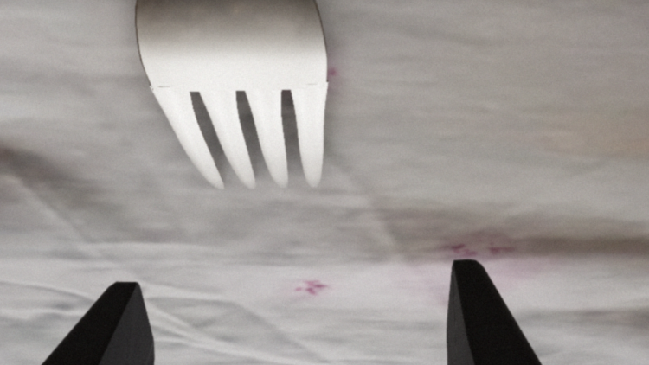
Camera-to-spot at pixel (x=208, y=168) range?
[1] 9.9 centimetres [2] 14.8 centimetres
2
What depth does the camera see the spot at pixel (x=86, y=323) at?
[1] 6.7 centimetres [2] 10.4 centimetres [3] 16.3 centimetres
2
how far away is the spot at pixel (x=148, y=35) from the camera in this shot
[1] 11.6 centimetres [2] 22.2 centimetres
1
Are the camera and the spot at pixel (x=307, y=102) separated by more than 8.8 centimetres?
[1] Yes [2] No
1
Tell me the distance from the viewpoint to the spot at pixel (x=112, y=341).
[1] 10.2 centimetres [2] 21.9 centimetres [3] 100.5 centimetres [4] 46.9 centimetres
1
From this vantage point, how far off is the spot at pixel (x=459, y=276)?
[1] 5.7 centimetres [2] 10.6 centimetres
2
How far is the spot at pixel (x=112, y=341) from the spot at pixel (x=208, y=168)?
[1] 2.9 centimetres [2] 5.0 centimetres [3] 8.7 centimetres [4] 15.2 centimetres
2
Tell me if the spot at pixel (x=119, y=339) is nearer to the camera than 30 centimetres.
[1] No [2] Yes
2
